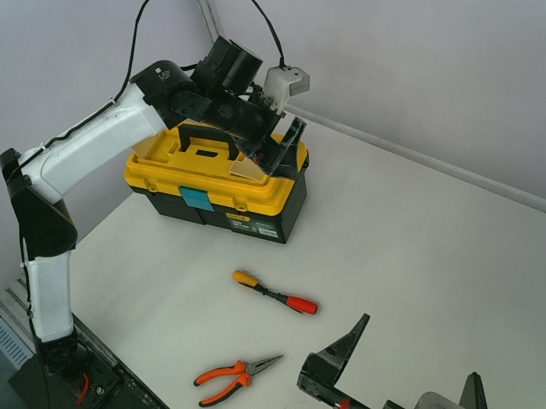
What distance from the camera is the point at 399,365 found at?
77.4 centimetres

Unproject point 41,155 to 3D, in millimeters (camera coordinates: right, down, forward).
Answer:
(-290, -61, 578)

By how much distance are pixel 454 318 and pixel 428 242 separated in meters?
0.160

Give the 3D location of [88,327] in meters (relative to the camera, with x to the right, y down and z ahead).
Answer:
(-0.377, 0.251, 0.941)

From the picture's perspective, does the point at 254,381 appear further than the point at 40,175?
Yes

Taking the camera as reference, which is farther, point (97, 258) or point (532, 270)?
point (97, 258)

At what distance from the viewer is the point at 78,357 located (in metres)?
0.834

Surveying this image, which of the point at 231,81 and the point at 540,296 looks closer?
the point at 231,81

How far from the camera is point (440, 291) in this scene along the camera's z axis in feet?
2.747

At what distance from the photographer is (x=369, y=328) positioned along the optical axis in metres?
0.822

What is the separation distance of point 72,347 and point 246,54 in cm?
56.5

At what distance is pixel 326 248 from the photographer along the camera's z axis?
94.0 centimetres

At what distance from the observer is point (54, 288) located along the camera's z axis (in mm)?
696

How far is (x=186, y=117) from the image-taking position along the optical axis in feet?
2.026

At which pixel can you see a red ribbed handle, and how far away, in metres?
(309, 308), 0.846 metres

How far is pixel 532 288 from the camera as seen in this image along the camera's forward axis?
80.7cm

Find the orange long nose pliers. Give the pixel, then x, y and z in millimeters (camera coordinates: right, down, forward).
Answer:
(254, 369), at (-33, 289, 804)

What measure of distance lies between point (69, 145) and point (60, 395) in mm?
517

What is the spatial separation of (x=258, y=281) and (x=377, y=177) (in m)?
0.353
